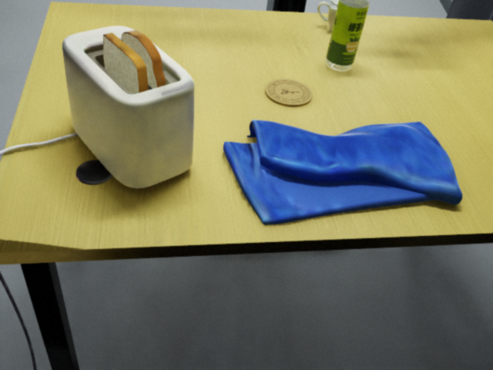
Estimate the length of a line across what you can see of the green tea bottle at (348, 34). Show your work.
Physical size ≈ 6.3 cm
Edges: (332, 30), (360, 37)
Apparent size = √((360 − 332)² + (37 − 30)²) = 29 px
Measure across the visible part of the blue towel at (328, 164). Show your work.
Physical size ≈ 37.5 cm
Edges: (234, 175), (445, 152)
Apparent size = √((445 − 234)² + (175 − 152)²) = 212 px
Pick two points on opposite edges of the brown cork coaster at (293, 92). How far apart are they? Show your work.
Physical size ≈ 9.8 cm
Edges: (265, 90), (312, 96)
Apparent size = √((312 − 265)² + (96 − 90)²) = 47 px
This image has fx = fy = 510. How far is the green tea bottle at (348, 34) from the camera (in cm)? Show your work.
Depth = focal length × physical size ÷ apparent size = 510 × 6.3 ÷ 29 = 110.8 cm
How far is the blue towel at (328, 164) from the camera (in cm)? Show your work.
Depth = focal length × physical size ÷ apparent size = 510 × 37.5 ÷ 212 = 90.2 cm
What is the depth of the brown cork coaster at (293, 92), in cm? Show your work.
Depth = focal length × physical size ÷ apparent size = 510 × 9.8 ÷ 47 = 106.3 cm
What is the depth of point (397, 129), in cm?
91.0
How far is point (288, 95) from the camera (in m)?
1.036
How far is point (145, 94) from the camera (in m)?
0.699
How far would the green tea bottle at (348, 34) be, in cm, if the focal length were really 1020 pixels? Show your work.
Depth = focal length × physical size ÷ apparent size = 1020 × 6.3 ÷ 29 = 221.6 cm
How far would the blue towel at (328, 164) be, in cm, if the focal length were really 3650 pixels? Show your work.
Depth = focal length × physical size ÷ apparent size = 3650 × 37.5 ÷ 212 = 645.6 cm
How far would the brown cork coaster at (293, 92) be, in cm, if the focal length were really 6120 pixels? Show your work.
Depth = focal length × physical size ÷ apparent size = 6120 × 9.8 ÷ 47 = 1276.1 cm
